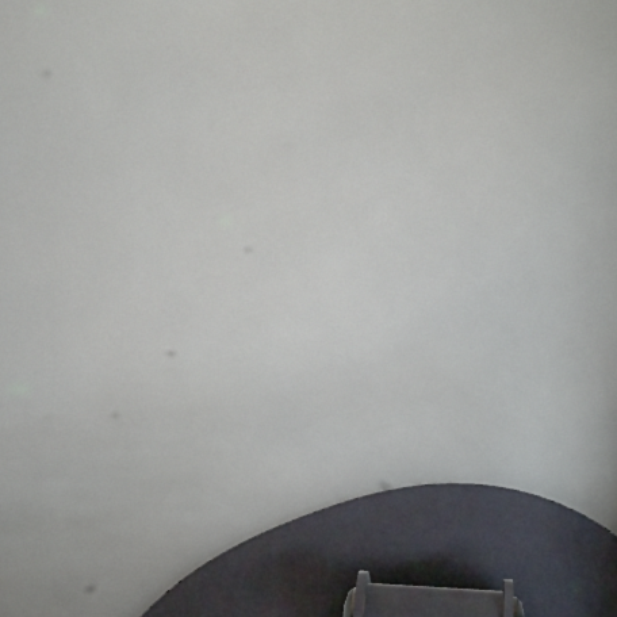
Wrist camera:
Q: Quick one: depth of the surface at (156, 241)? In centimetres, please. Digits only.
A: 17.5
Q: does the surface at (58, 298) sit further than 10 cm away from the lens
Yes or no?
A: Yes
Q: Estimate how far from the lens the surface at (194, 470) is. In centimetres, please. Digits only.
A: 15.9
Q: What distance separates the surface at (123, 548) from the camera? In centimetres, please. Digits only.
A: 15.5
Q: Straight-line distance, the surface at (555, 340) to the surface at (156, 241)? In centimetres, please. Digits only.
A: 5.9
